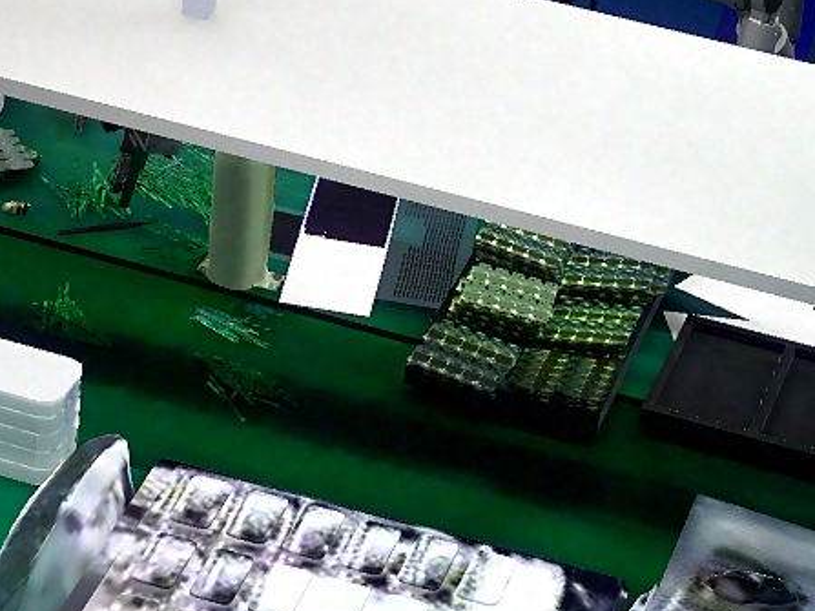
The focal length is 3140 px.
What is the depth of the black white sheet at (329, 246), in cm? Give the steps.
Real span ≈ 11.1 cm
Opposite edges: (298, 239), (384, 261)
Apparent span = sqrt((384 - 298)^2 + (261 - 239)^2) = 89 px
Depth = focal length * real span / apparent span = 3140 * 11.1 / 89 = 391.6 cm
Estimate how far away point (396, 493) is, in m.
3.435
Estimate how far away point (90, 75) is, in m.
3.212
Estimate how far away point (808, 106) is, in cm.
330.4
